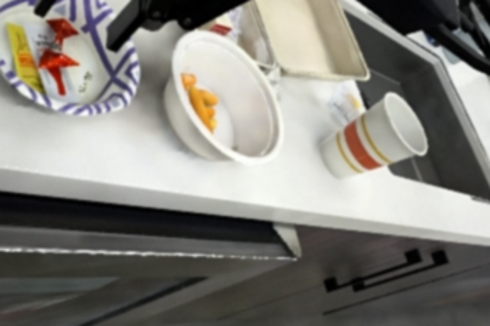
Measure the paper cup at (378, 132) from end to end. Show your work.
Physical span: about 13.5 cm
Endpoints: (319, 150), (418, 120)
Span in the image = sqrt((418 - 319)^2 + (150 - 120)^2) = 103 px
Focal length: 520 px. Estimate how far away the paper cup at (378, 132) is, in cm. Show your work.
Depth = focal length * physical span / span in the image = 520 * 13.5 / 103 = 68.2 cm
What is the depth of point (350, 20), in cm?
115.3
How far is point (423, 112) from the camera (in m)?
1.38
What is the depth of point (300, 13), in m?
0.82
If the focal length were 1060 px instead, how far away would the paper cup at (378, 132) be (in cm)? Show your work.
Depth = focal length * physical span / span in the image = 1060 * 13.5 / 103 = 138.9 cm
